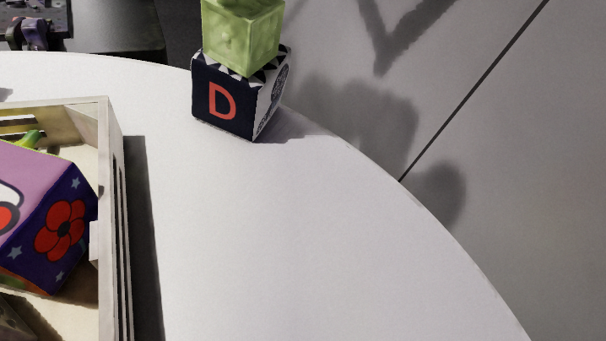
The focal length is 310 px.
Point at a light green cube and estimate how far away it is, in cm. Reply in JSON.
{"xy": [250, 44], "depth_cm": 26.5}
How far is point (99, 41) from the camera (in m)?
0.529
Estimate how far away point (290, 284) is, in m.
0.271
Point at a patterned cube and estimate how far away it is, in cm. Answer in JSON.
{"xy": [233, 114], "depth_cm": 32.9}
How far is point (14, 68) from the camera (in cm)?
36.2
